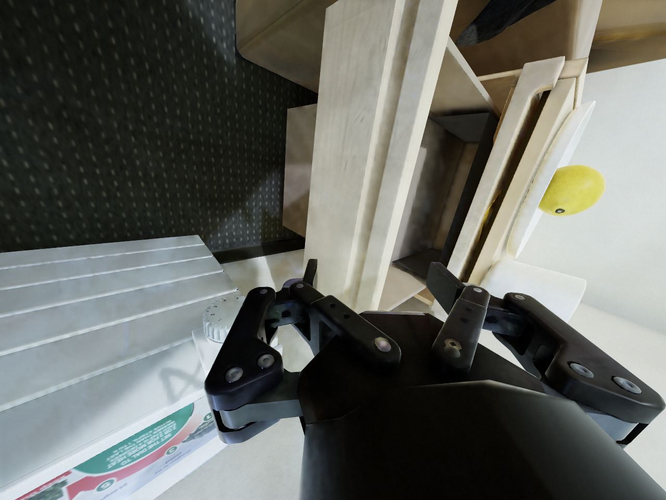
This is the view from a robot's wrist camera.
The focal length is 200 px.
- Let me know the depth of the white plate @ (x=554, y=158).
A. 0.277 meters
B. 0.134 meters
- A
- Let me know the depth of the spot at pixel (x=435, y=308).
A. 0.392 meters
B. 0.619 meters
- A
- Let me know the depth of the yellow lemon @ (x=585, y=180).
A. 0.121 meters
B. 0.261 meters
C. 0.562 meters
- B
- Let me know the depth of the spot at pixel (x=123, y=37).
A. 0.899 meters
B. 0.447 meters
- B
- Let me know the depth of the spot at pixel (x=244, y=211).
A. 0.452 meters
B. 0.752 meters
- B
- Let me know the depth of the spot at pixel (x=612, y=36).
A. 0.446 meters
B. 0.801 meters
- A
